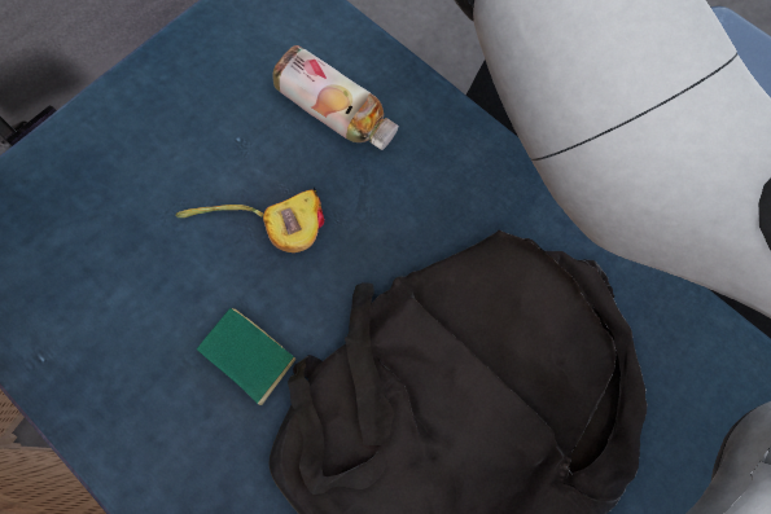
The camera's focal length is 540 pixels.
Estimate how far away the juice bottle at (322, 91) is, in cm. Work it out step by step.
Physical span ≈ 16.1 cm
Opposite edges: (278, 62), (378, 128)
Apparent span = √((378 − 278)² + (128 − 62)²) = 120 px
Depth = focal length × physical span / apparent span = 540 × 16.1 / 120 = 72.5 cm
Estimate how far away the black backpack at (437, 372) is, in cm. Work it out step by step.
Physical span ≈ 41.4 cm
Opposite edges: (293, 372), (641, 372)
Apparent span = 641 − 293 = 348 px
Depth = focal length × physical span / apparent span = 540 × 41.4 / 348 = 64.2 cm
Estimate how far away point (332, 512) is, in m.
0.59
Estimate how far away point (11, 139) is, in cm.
153.1
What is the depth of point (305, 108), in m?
0.73
